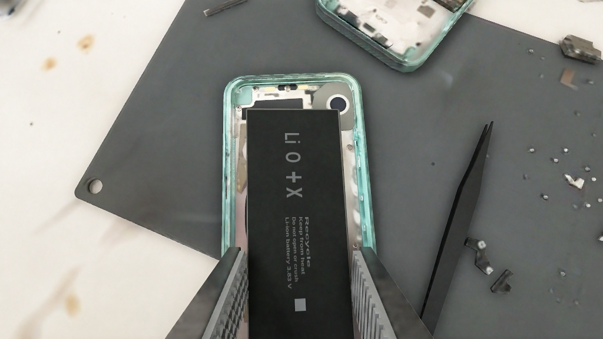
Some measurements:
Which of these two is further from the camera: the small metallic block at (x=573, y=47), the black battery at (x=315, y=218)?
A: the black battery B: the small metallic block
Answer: B: the small metallic block
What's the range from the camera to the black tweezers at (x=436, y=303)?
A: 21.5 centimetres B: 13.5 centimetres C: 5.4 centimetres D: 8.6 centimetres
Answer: B: 13.5 centimetres
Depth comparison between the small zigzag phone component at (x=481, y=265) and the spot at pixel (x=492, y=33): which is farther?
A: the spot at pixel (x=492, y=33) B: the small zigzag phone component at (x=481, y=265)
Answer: A: the spot at pixel (x=492, y=33)
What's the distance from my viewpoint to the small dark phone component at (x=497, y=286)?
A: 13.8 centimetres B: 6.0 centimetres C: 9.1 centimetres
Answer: A: 13.8 centimetres
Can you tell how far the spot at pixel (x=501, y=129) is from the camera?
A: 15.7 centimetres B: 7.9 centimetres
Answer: A: 15.7 centimetres
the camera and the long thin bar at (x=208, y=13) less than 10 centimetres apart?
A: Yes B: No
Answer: B: No
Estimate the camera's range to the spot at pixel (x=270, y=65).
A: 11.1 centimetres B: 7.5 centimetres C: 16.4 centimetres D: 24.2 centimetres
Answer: C: 16.4 centimetres
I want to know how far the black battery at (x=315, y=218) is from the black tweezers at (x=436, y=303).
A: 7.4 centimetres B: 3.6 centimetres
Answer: A: 7.4 centimetres
